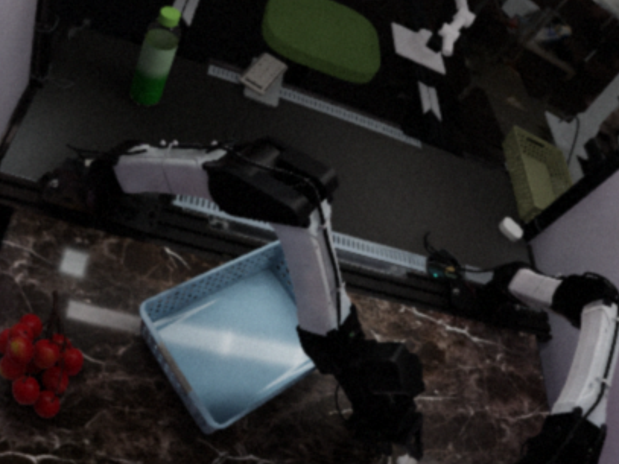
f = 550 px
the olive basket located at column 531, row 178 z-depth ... 1527 mm
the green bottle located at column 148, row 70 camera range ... 977 mm
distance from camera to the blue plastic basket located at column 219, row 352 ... 844 mm
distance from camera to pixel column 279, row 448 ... 797 mm
